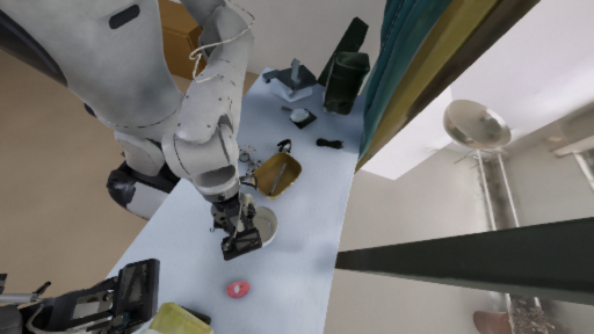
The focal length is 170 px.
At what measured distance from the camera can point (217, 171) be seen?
35.2cm

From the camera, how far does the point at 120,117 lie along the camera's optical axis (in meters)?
0.460

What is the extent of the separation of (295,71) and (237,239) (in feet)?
2.336

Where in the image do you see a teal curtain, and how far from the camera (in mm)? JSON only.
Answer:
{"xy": [388, 73], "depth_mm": 449}

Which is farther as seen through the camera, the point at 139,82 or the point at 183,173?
the point at 139,82

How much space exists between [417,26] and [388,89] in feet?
0.467

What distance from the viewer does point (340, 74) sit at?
2.235 feet

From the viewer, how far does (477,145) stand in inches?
35.53

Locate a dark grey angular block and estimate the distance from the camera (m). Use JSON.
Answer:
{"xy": [302, 80], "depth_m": 0.814}

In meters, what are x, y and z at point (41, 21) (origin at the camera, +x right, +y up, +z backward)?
(-0.349, 0.198, -0.236)

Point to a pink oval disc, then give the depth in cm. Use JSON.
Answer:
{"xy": [231, 291], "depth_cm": 46.2}

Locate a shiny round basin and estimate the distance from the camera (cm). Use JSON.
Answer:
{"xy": [464, 117], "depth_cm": 108.3}

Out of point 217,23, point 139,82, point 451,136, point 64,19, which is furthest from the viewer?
point 451,136

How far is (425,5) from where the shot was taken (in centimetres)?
33.2

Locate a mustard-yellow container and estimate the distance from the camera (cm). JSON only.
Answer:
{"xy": [267, 169], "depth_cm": 65.6}

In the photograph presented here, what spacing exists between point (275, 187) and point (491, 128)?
1314 millimetres

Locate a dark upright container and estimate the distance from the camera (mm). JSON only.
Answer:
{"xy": [339, 85], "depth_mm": 716}

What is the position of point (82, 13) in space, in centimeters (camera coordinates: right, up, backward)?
(-31.4, 22.5, -25.4)

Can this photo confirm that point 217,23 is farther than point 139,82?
No

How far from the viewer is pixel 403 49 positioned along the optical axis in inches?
15.23

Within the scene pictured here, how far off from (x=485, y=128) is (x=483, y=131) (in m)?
0.023

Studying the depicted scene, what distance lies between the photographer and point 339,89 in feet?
2.407

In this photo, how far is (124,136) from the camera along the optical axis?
1.799 feet
